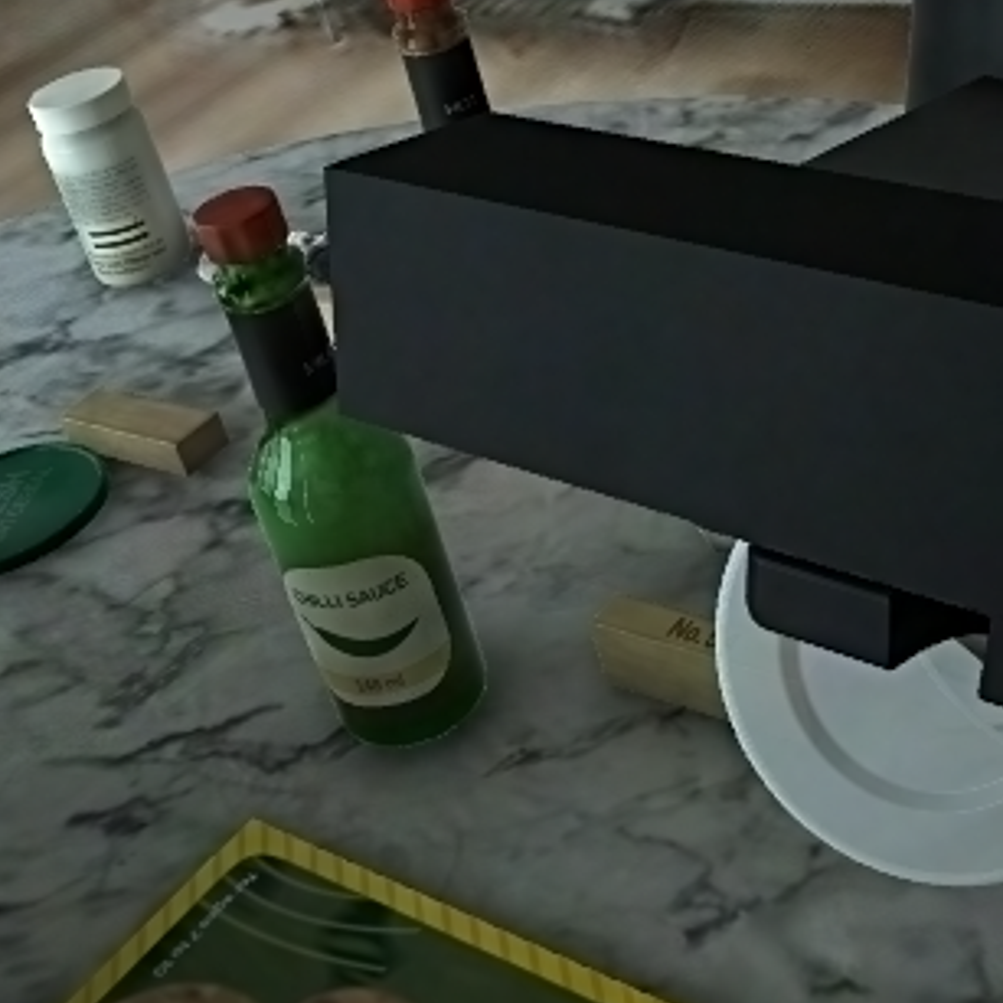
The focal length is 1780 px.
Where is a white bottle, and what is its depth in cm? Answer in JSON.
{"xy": [109, 204], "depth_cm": 84.4}
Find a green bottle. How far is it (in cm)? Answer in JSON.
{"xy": [341, 589], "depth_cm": 50.8}
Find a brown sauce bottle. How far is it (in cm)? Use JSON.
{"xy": [419, 37], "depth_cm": 60.5}
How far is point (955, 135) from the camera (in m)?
0.176
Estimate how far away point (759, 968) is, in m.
0.445
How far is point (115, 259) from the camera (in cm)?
86.0
